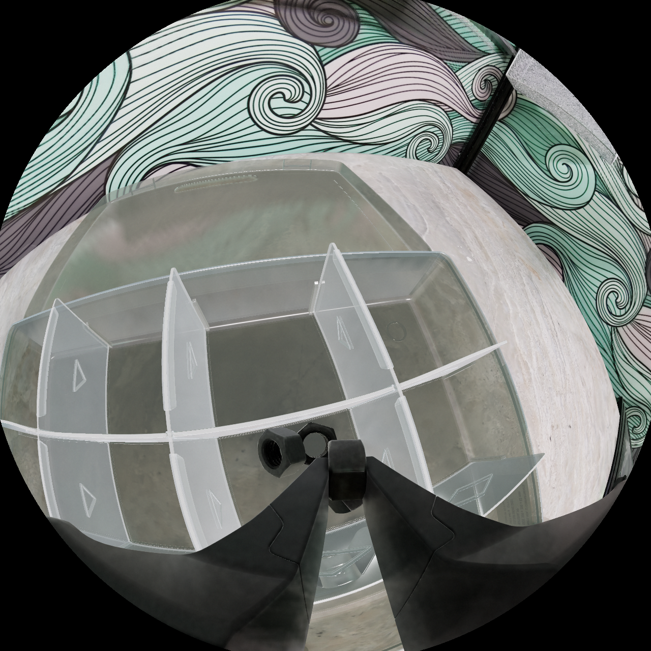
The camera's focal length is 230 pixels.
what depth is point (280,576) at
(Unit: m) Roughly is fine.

0.02 m from the camera.

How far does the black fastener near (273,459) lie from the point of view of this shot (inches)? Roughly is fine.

I'd estimate 4 in.

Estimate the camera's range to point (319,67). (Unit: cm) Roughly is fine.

It's 18 cm away.

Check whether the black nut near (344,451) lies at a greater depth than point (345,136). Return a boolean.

False

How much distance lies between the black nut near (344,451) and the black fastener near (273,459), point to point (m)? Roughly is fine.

roughly 0.05 m

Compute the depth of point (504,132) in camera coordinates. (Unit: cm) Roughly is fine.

30 cm or so.

